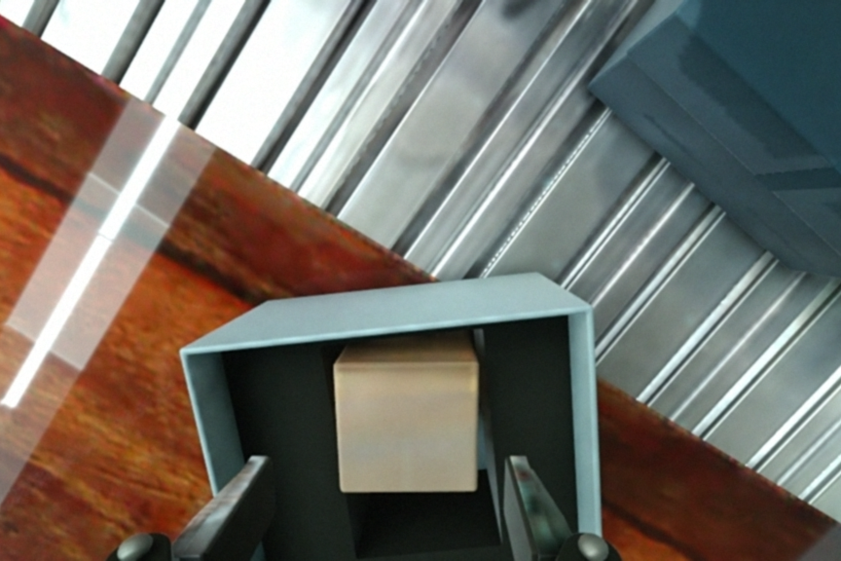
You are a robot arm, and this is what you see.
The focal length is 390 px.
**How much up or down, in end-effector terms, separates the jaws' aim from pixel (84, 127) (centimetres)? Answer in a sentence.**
In the tool frame, the up-or-down offset from the tool line to pixel (84, 127) is 12.6 cm up.

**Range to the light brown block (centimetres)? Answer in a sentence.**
The z-distance from the camera to the light brown block is 15.7 cm.

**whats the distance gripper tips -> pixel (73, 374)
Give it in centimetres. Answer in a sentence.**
The distance from the fingertips to pixel (73, 374) is 20.3 cm.

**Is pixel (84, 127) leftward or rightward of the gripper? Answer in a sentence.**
Relative to my fingers, pixel (84, 127) is on my left.

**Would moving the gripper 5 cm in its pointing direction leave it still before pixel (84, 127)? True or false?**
true

